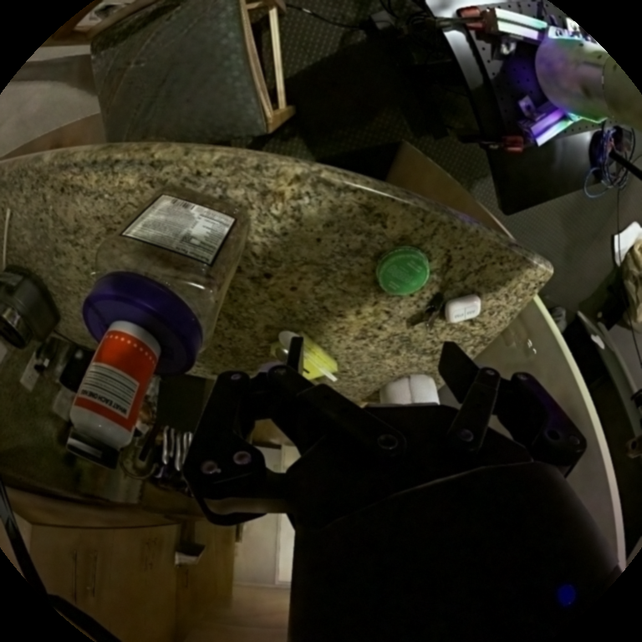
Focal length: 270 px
**Question:** Which is farther out, the green lid near [405, 278] or the white bottle near [114, 399]?
A. the green lid B. the white bottle
**Answer:** A

**Question:** Point [94, 471] or point [86, 208], which one's closer?
A. point [94, 471] B. point [86, 208]
**Answer:** B

**Question:** Depth reading at point [130, 470]?
A. 23 cm B. 40 cm C. 69 cm D. 119 cm
**Answer:** D

**Question:** what is distance of point [363, 104] to the camera
A. 87 cm B. 32 cm C. 53 cm
**Answer:** A

**Question:** Given point [295, 310] and point [269, 488], return the one farther from the camera.
A. point [295, 310] B. point [269, 488]
**Answer:** A

**Question:** For this image, determine the depth of point [498, 437].
A. 7 cm B. 4 cm
**Answer:** A

**Question:** Report the point-to-point distance between the white bottle near [114, 399] and the green lid near [405, 278].
A. 34 cm B. 49 cm C. 23 cm D. 16 cm
**Answer:** A

